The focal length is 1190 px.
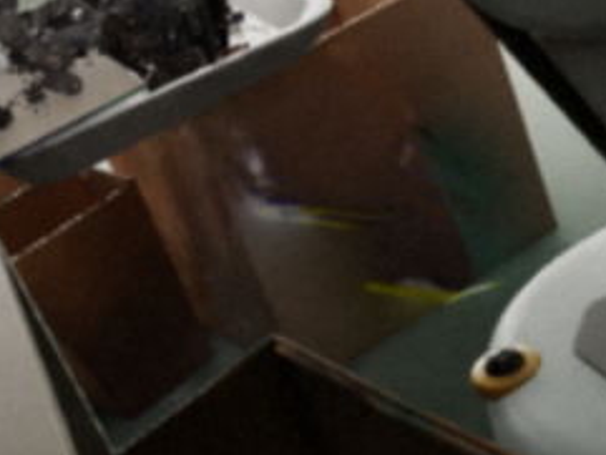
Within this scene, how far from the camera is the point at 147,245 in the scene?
1834 millimetres

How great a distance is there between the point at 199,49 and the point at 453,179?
810mm

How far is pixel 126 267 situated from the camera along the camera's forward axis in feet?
5.967

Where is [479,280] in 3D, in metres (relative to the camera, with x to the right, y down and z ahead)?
(0.270, 0.080, 1.851)

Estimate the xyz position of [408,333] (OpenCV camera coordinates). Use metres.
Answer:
(0.157, 0.157, 1.797)

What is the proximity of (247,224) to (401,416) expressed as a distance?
2.742 ft

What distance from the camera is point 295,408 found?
100.1cm

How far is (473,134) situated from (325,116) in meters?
0.254

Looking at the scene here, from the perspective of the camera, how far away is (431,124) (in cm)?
174.5

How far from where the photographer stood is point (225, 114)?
1.588 meters

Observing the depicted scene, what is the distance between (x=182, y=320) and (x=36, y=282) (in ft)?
0.857

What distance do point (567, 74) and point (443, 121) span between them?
84.2 cm

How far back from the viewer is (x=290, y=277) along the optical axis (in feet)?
5.573

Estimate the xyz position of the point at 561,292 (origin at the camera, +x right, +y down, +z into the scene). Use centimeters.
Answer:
(26.6, 6.6, 124.2)

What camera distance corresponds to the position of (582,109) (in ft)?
3.154

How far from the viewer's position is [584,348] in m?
1.140

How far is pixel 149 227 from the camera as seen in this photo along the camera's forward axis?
72.13 inches
